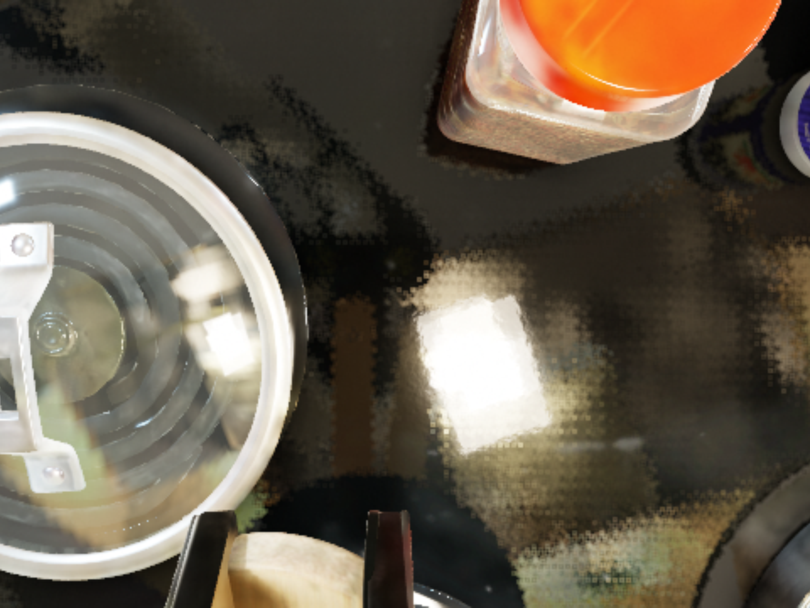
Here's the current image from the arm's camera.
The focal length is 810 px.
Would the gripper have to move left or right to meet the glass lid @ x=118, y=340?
left
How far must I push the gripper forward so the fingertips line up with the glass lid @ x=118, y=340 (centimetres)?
approx. 14.6 centimetres
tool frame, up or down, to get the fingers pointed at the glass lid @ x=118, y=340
down
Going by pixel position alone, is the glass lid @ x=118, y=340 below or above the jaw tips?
above
